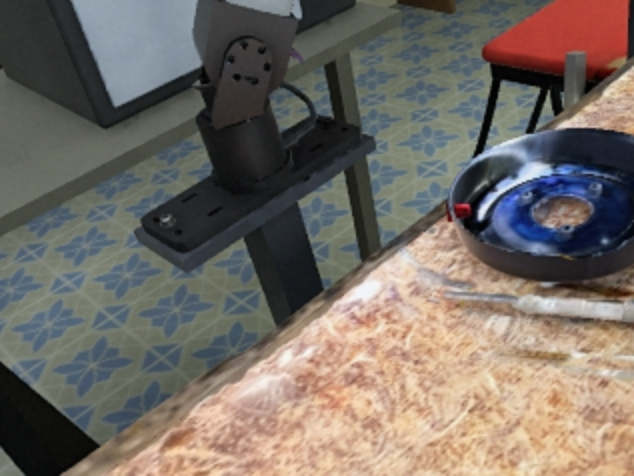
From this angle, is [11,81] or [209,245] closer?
[209,245]

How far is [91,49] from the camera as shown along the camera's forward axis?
3.677ft

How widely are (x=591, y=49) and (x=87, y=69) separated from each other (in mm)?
952

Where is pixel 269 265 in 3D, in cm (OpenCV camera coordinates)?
(-4.3, 2.6, 66.0)

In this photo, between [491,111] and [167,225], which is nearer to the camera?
[167,225]

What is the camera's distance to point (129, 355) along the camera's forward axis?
2.055 meters

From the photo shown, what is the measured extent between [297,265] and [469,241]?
23.2 cm

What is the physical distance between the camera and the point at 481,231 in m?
0.505

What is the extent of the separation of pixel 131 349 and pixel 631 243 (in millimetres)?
1832

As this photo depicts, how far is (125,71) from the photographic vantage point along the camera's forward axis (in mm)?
1162

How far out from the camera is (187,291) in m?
2.248

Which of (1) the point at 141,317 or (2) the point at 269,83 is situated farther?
(1) the point at 141,317

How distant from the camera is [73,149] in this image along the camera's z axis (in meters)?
1.156

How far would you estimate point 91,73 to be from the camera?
1.135 metres

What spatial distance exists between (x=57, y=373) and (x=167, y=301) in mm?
377

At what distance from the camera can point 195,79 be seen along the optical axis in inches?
49.30

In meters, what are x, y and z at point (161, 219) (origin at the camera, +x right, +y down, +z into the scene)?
(-0.123, -0.014, 0.587)
